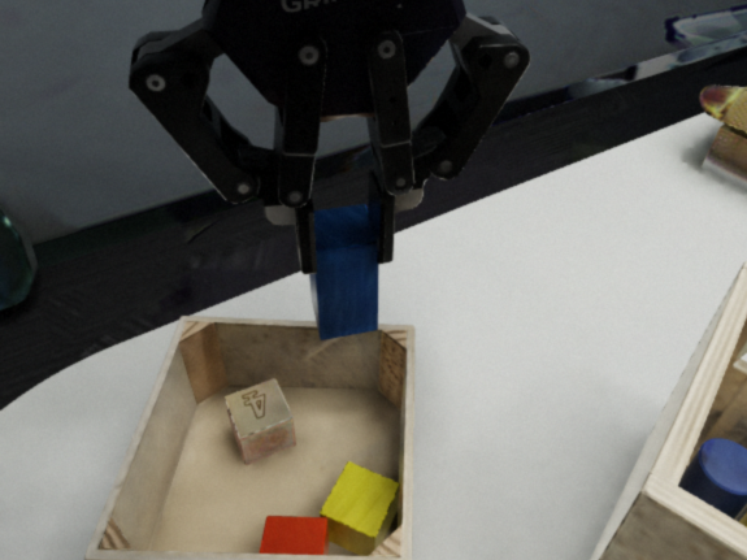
How wide must the gripper open to fit around the natural wood block seen at <266, 422> (cm)? Leave out the unit.

3.1

Looking at this photo, what's the depth of the natural wood block seen at <266, 422> (cm)? Leave out the unit.

32.6

What distance is the yellow cube seen at <352, 506> from the camera at (cm)? Leave out the unit.

29.5

Estimate the camera's range to the blue block seen at <343, 282>. I need it in cm. Leave out the unit.

27.3

